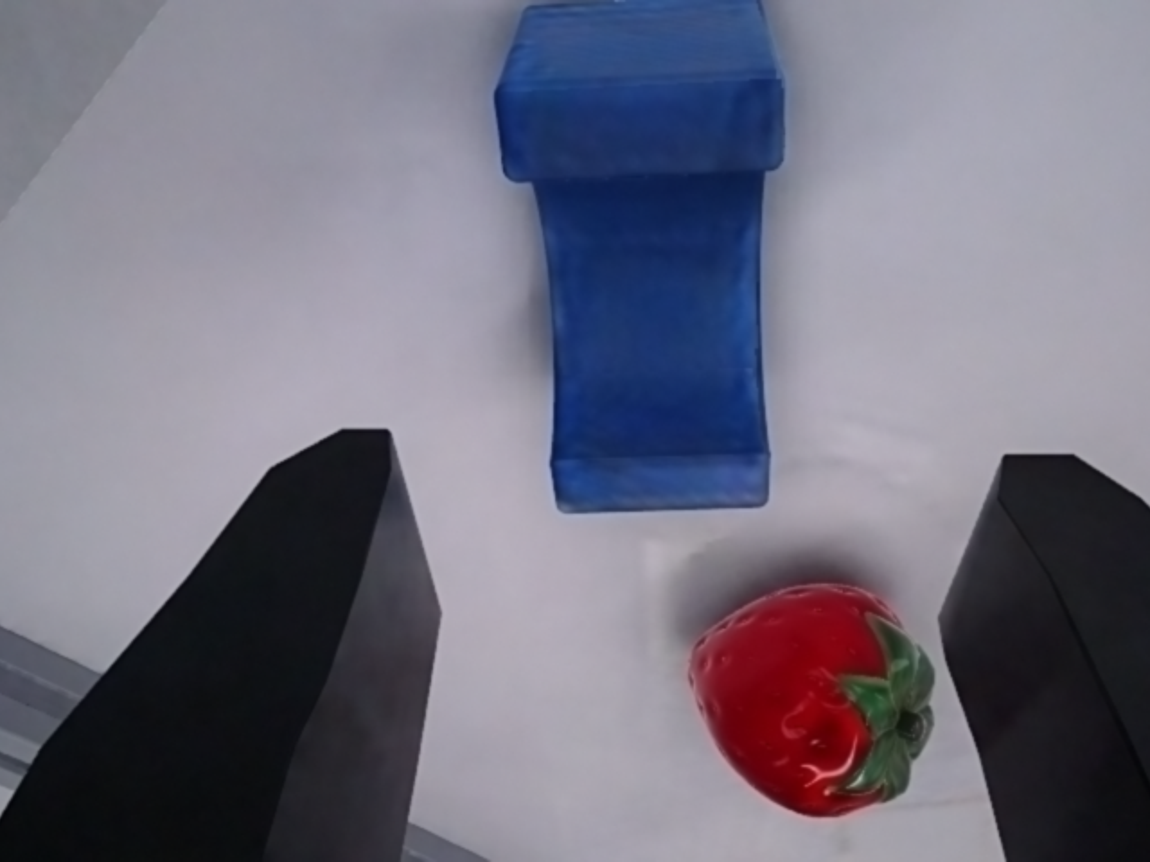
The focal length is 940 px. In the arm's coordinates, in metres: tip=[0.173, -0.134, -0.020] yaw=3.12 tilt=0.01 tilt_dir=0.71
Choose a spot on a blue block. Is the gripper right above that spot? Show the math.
Blue block: pixel (680, 106)
Spot straight below the gripper: (681, 272)
Offset right in the picture ≈ -0.002 m
Offset up in the picture ≈ 0.030 m
Picture right, in the arm's axes = (cos(yaw), sin(yaw)) = (cos(3.12), sin(3.12)) = (-1.000, 0.022)
Picture up, in the arm's axes = (-sin(yaw), cos(yaw)) = (-0.022, -1.000)
Move = offset right × picture right + offset up × picture up = -0.002 × (-1.000, 0.022) + 0.030 × (-0.022, -1.000) = (0.001, -0.030) m
New position = tip + move = (0.173, -0.134) + (0.001, -0.030) = (0.174, -0.164) m
Length of the move = √(0.001² + (-0.030)²) = 0.030 m
Lined up (within 0.02 m)? 0.030 ≥ 0.02, so no
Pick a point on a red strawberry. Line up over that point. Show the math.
Red strawberry: pixel (798, 724)
Spot straight below the gripper: (681, 272)
Offset right in the picture ≈ 0.021 m
Offset up in the picture ≈ -0.071 m
Picture right, in the arm's axes = (cos(yaw), sin(yaw)) = (cos(3.12), sin(3.12)) = (-1.000, 0.022)
Picture up, in the arm's axes = (-sin(yaw), cos(yaw)) = (-0.022, -1.000)
Move = offset right × picture right + offset up × picture up = 0.021 × (-1.000, 0.022) + (-0.071) × (-0.022, -1.000) = (-0.019, 0.071) m
New position = tip + move = (0.173, -0.134) + (-0.019, 0.071) = (0.154, -0.063) m
Length of the move = √((-0.019)² + 0.071²) = 0.073 m
Already lined up (within 0.02 m)? 0.073 ≥ 0.02, so no
